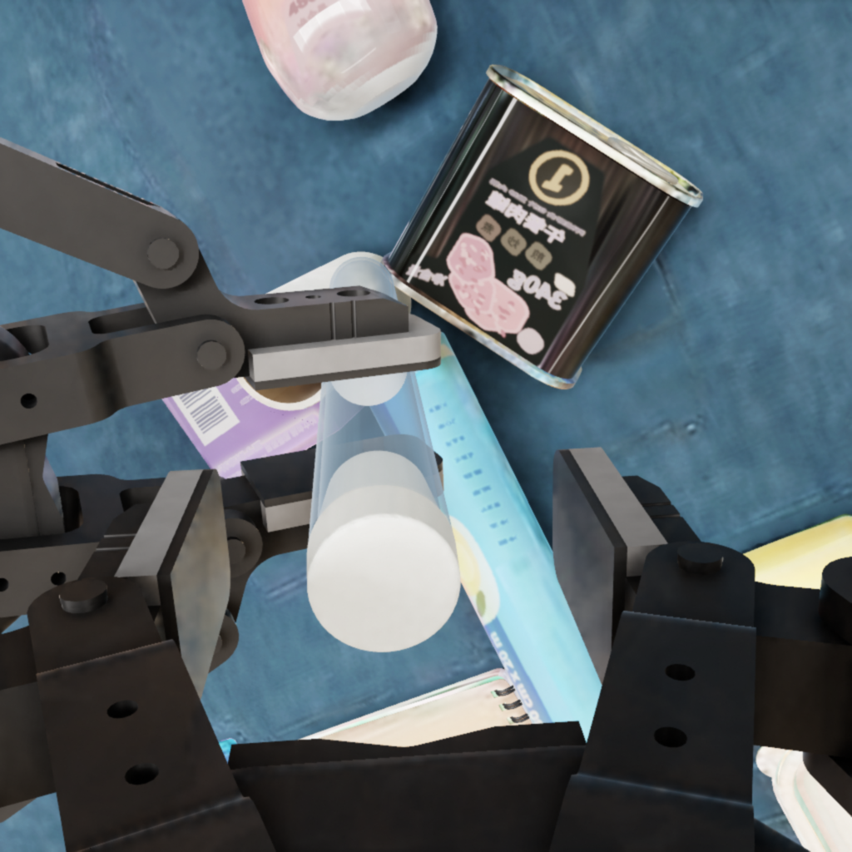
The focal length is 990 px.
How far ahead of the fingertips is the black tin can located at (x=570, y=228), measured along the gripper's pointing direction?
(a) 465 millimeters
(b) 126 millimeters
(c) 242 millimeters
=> (c) 242 millimeters
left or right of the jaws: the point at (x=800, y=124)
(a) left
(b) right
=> (b) right
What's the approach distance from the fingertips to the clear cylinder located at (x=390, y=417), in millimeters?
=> 15 millimeters
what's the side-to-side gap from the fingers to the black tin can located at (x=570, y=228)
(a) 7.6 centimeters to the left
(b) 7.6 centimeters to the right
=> (b) 7.6 centimeters to the right
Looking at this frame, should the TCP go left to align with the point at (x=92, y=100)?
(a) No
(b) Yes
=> (b) Yes
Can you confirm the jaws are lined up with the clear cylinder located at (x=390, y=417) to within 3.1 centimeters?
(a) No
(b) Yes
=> (b) Yes
